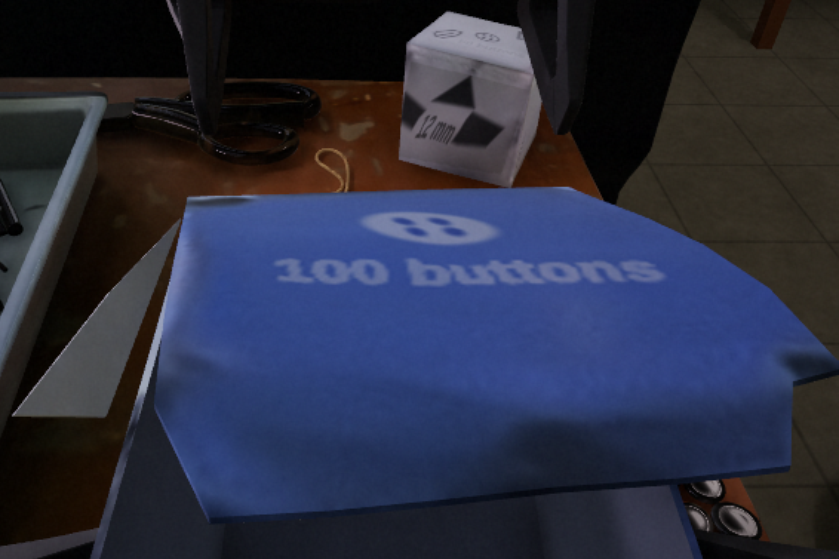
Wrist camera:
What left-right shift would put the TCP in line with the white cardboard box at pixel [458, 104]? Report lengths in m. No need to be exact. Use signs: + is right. +0.05
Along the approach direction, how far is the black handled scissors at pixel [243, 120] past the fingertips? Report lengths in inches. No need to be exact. 14
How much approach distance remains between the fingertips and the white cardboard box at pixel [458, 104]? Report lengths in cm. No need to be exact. 32
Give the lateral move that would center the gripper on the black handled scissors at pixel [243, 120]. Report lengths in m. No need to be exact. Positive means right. -0.08
